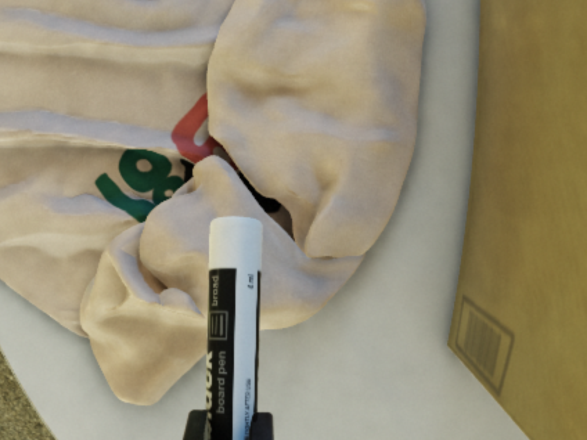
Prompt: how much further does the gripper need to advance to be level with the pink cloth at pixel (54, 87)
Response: Around 7.1 in to go.

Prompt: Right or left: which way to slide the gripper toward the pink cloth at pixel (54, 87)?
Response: That's left.

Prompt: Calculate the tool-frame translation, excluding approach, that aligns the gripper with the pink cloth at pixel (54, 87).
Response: The gripper should go 5.0 in to the left and 4.8 in up.

